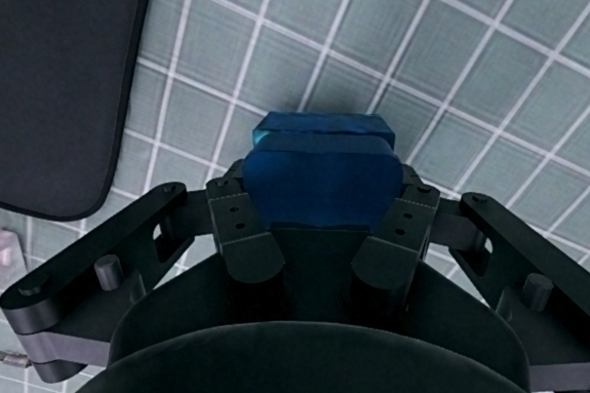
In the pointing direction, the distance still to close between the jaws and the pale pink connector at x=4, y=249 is 0.8 inches.
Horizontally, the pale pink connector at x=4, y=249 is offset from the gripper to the left.
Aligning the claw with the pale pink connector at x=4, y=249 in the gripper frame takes 9.4 inches to the left and 3.1 inches down.
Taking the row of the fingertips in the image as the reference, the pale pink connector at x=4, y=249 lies below it.
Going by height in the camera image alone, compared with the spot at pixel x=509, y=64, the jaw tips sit lower.
